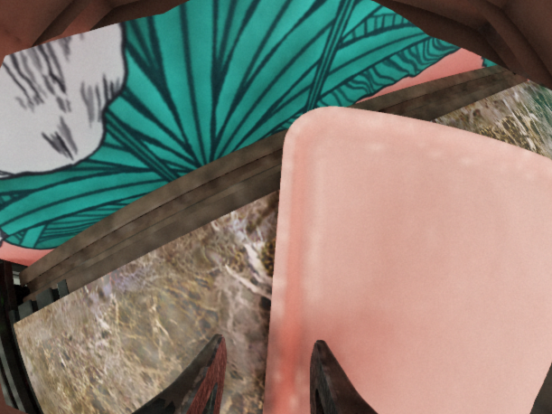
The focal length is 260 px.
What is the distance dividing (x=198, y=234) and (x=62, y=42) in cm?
11.5

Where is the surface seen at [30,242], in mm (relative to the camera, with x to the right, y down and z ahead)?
(-209, 29, 149)

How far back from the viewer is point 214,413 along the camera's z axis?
0.071 meters

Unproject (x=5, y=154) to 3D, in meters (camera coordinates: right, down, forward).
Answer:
(-0.146, -0.029, 0.083)

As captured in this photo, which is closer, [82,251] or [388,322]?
[388,322]

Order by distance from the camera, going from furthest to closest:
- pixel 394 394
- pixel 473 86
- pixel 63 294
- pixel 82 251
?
1. pixel 473 86
2. pixel 82 251
3. pixel 63 294
4. pixel 394 394

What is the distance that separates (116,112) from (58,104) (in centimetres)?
3.3

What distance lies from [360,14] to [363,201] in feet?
0.389

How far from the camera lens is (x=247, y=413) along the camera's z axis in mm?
100

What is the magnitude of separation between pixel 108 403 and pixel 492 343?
0.759 feet

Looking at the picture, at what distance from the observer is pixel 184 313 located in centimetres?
11.8

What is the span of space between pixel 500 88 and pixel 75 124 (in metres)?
0.389

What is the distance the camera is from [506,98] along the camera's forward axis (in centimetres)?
17.5

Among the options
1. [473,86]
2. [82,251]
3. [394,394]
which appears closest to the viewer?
[394,394]

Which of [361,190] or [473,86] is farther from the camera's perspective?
[473,86]

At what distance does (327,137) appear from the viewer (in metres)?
0.147

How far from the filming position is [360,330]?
0.366ft

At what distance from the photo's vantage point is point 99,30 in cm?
7.2

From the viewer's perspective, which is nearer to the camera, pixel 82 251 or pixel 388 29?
pixel 388 29

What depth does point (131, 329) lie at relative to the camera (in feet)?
0.373

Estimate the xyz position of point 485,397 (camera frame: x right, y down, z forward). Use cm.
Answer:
(12.9, 11.7, 9.1)

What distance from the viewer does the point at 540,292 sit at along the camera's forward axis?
0.110m

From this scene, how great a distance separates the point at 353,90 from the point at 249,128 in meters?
0.098
